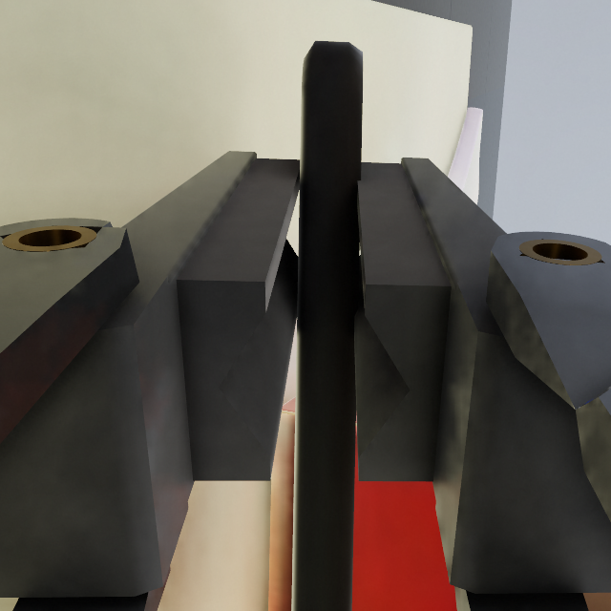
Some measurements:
The depth of the pale curved strip is 488 mm.
For the fingers to line up with the pale curved strip, the hand should shift 94 mm to the right.
